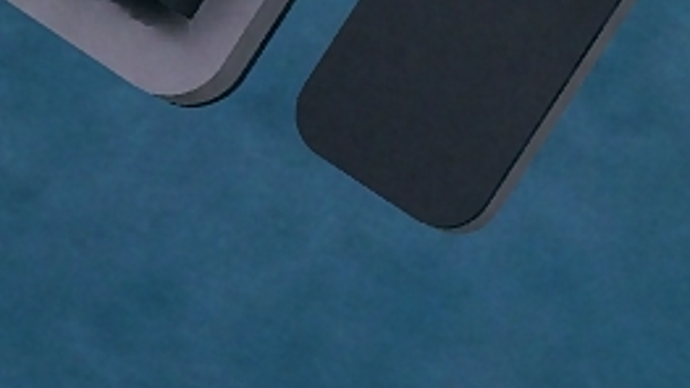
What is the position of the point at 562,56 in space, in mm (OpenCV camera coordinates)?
(21, -13, 393)

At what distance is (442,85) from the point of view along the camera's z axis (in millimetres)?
395

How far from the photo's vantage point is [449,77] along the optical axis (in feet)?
1.296

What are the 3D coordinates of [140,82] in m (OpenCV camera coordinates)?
(-0.016, -0.008, 0.306)

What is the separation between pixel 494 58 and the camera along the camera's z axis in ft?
1.293

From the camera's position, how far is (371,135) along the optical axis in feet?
1.301

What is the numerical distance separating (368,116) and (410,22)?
1.0 centimetres

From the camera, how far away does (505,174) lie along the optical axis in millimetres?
393

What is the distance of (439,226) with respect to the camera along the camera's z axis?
39.4cm

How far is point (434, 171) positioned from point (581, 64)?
1.8 centimetres

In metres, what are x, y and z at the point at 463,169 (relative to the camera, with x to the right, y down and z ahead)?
(0.012, -0.002, 0.394)

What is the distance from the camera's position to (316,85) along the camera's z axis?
39.8cm

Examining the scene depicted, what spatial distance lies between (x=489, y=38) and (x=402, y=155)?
0.047 ft

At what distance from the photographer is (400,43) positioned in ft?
1.302

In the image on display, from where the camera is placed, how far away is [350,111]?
1.303ft
